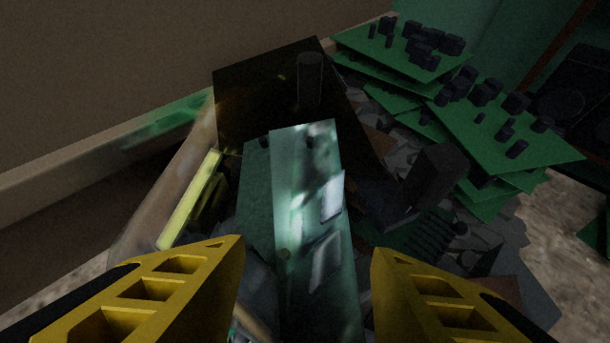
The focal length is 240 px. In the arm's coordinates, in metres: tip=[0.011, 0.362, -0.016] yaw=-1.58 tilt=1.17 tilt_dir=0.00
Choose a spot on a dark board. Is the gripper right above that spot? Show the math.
Dark board: pixel (252, 94)
Spot straight below the gripper: (306, 279)
Gap right in the image ≈ -0.062 m
Gap up in the image ≈ 0.149 m
Image right, in the arm's axes = (cos(yaw), sin(yaw)) = (cos(-1.58), sin(-1.58)) = (-0.009, -1.000)
Image up, in the arm's axes = (-sin(yaw), cos(yaw)) = (1.000, -0.009)
Move = gap right * image right + gap up * image up = -0.062 * (-0.009, -1.000) + 0.149 * (1.000, -0.009) = (0.150, 0.061) m
Target = tip + move = (0.011, 0.362) + (0.150, 0.061) = (0.161, 0.423) m
Length of the move = sqrt(0.150^2 + 0.061^2) = 0.162 m
Lined up (within 0.02 m)? 0.162 >= 0.02, so no
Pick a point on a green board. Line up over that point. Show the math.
Green board: pixel (313, 212)
Spot straight below the gripper: (306, 279)
Gap right in the image ≈ 0.001 m
Gap up in the image ≈ 0.038 m
Image right, in the arm's axes = (cos(yaw), sin(yaw)) = (cos(-1.58), sin(-1.58)) = (-0.009, -1.000)
Image up, in the arm's axes = (-sin(yaw), cos(yaw)) = (1.000, -0.009)
Move = gap right * image right + gap up * image up = 0.001 * (-0.009, -1.000) + 0.038 * (1.000, -0.009) = (0.038, -0.001) m
Target = tip + move = (0.011, 0.362) + (0.038, -0.001) = (0.049, 0.361) m
Length of the move = sqrt(0.038^2 + (-0.001)^2) = 0.038 m
Lined up before moving (within 0.02 m)? 0.038 >= 0.02, so no
